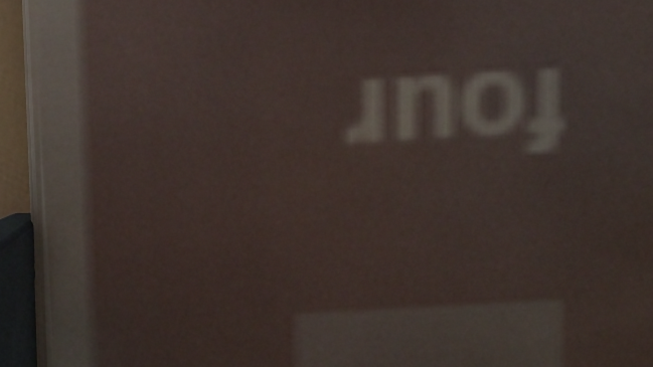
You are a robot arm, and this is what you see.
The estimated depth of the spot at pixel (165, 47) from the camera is 8.7 centimeters.
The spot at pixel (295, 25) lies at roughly 8.7 centimeters from the camera.
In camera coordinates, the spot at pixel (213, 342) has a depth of 9.0 centimeters.
